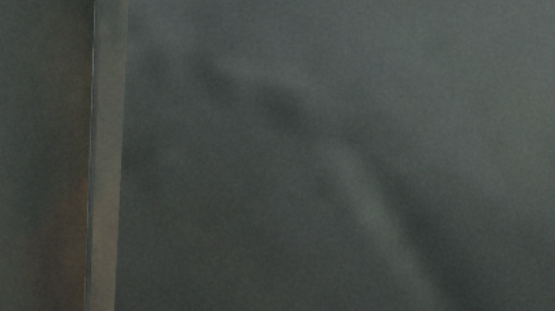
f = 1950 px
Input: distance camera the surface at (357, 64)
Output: 834 millimeters
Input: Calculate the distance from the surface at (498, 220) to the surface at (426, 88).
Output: 72 millimeters
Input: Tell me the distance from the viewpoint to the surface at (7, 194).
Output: 764 millimeters
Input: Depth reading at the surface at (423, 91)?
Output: 832 millimeters
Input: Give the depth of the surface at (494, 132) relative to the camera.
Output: 833 millimeters
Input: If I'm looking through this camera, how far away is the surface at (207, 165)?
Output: 885 millimeters
